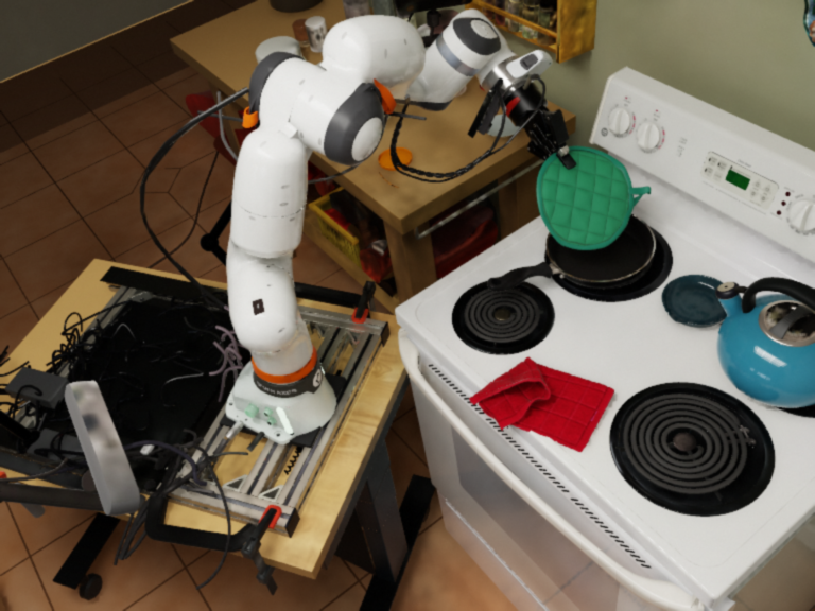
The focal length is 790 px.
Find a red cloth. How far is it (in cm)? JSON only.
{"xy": [561, 416], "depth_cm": 132.7}
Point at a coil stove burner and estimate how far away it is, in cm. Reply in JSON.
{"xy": [682, 438], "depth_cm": 126.5}
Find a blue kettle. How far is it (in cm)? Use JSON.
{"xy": [789, 388], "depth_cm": 122.3}
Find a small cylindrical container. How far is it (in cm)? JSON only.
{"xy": [315, 38], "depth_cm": 226.4}
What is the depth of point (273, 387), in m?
1.451
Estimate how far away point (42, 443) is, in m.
1.556
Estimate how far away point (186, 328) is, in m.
1.792
